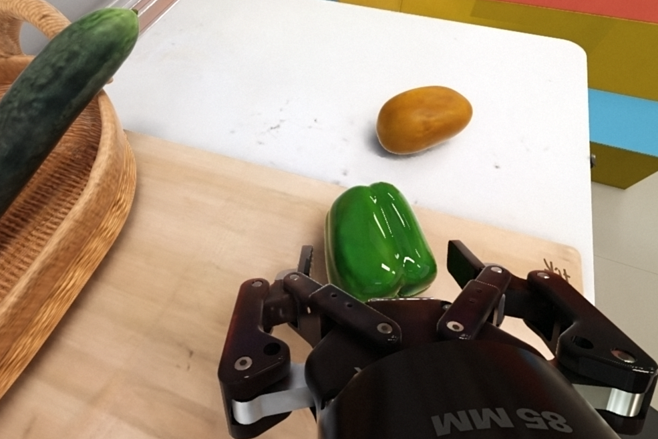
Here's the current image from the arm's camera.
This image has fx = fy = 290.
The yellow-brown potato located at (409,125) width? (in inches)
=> 2.4 inches
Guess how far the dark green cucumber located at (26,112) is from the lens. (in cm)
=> 20.3 centimeters
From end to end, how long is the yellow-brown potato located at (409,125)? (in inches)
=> 3.6 inches
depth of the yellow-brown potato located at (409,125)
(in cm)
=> 27.4 centimeters
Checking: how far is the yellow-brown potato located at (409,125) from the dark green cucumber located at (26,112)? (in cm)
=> 29.7 centimeters
